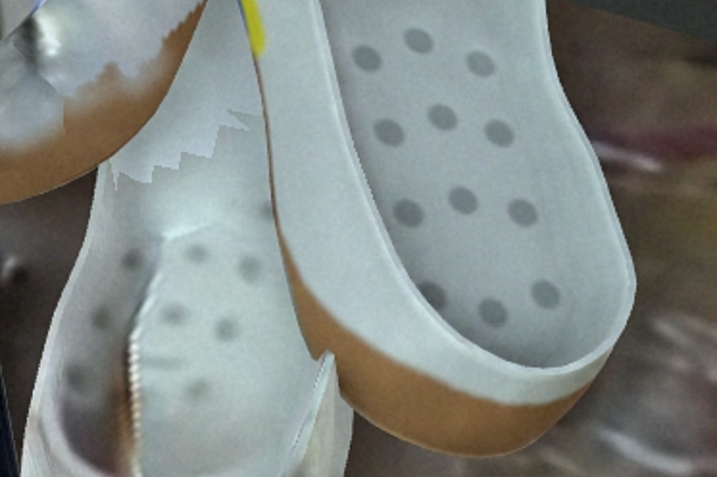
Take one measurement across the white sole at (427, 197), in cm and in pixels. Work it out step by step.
Physical span ≈ 8.1 cm
Endpoints: (275, 228), (599, 163)
Span in the image = √((599 − 275)² + (228 − 163)²) = 330 px
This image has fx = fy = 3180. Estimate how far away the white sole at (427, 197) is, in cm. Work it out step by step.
Depth = focal length × physical span ÷ span in the image = 3180 × 8.1 ÷ 330 = 78.1 cm
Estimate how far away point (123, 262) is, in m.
0.781
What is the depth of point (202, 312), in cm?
77.1
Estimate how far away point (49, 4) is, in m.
0.766
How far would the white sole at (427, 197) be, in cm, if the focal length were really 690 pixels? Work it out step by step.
Depth = focal length × physical span ÷ span in the image = 690 × 8.1 ÷ 330 = 16.9 cm
